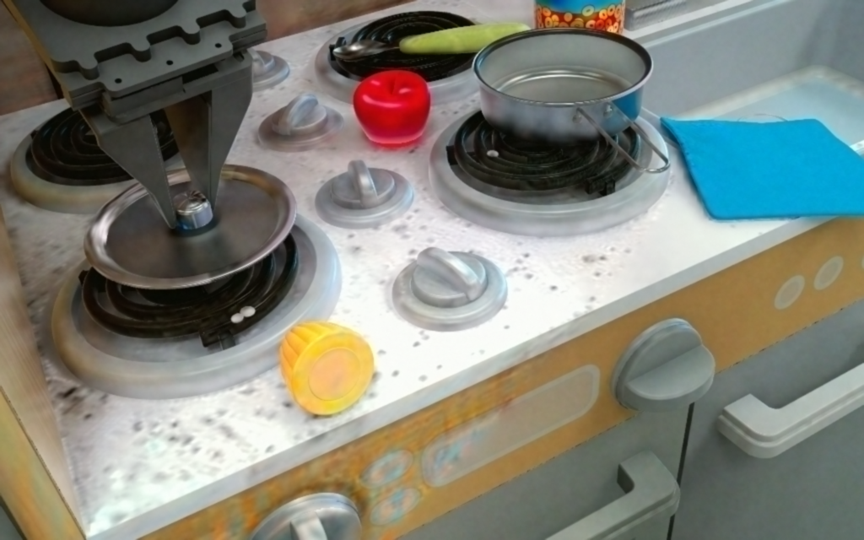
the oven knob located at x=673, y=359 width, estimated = 5.2 centimetres
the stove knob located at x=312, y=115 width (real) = 2.2 centimetres
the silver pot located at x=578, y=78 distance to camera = 51.6 centimetres
